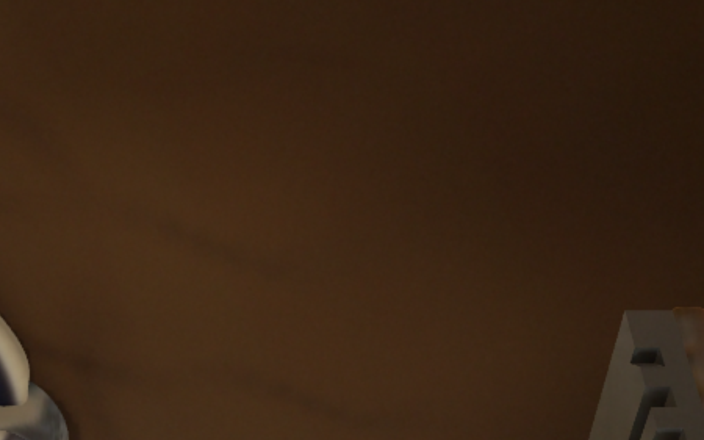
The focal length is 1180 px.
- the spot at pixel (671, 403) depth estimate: 0.094 meters
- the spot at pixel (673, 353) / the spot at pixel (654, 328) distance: 0.003 meters
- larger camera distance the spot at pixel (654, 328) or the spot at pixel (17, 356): the spot at pixel (17, 356)
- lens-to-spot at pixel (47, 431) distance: 0.333 meters
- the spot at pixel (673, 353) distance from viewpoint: 0.096 meters
